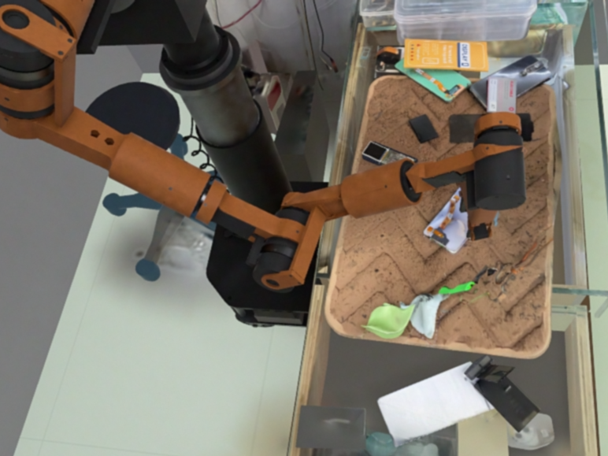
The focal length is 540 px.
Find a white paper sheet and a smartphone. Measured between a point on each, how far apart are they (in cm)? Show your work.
White paper sheet: pixel (439, 411), depth ≈ 91.9 cm
Smartphone: pixel (527, 79), depth ≈ 115.9 cm
Gap in the image plane ≈ 69.2 cm
Depth gap = 115.9 - 91.9 = 24.0 cm
Total distance = √(gap in the image plane² + depth gap²) = √(69.2² + 24.0²) = 73.2 cm
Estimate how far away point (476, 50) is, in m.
1.221
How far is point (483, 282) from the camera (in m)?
0.996
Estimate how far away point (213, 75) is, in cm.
102.6
